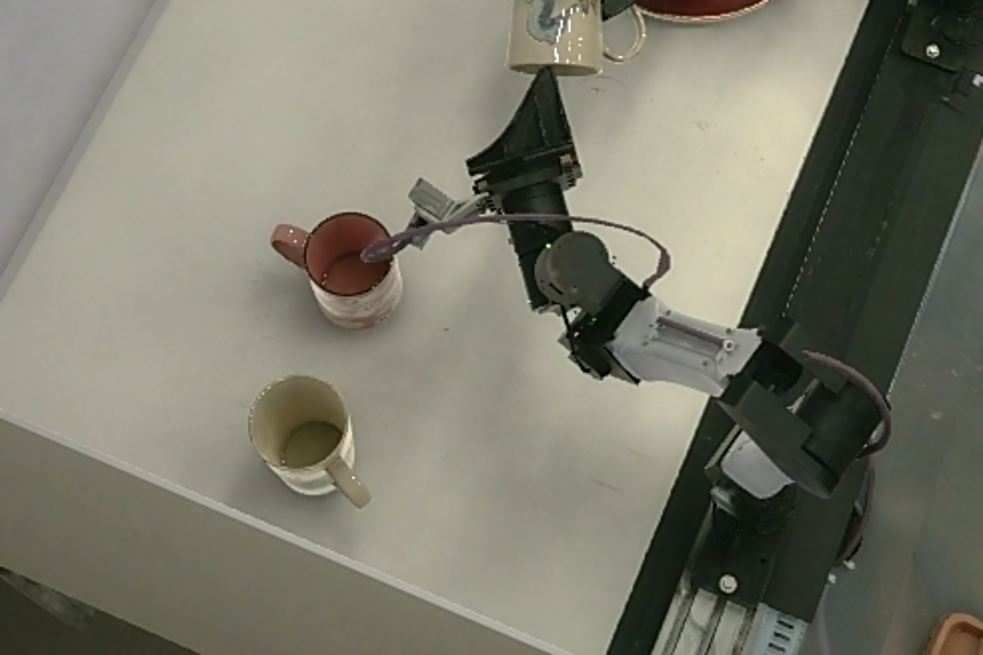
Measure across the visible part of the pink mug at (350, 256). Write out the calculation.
True span ≈ 9.1 cm
Opposite edges: (312, 287), (386, 229)
Span in pixels = sqrt((386 - 312)^2 + (287 - 229)^2) = 94 px
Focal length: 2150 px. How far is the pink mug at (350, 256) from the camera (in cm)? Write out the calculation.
Distance from the camera = focal length * true span / span in pixels = 2150 * 9.1 / 94 = 208.1 cm
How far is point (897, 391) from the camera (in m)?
2.18
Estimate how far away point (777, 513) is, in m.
2.05
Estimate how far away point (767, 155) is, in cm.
228.1
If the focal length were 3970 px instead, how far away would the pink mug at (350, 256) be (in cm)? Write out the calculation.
Distance from the camera = focal length * true span / span in pixels = 3970 * 9.1 / 94 = 384.3 cm
